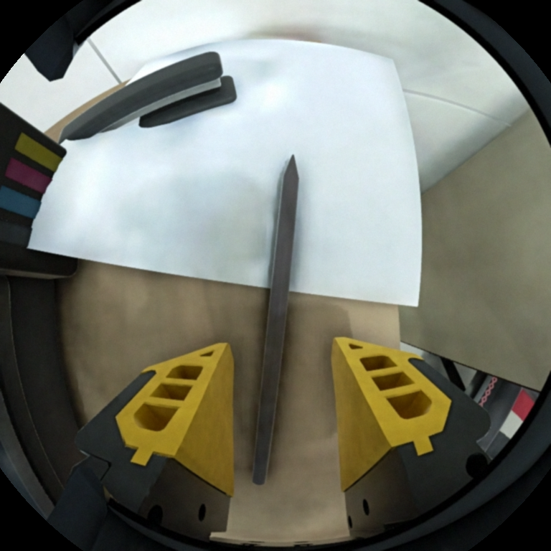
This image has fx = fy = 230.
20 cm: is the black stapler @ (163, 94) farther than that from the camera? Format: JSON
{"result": false}
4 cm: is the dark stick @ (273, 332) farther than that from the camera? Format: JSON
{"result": true}
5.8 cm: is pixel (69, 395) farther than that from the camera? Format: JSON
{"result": true}
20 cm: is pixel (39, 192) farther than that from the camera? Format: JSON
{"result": false}
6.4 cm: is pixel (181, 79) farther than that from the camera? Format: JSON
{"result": true}
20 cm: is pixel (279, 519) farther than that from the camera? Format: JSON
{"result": false}
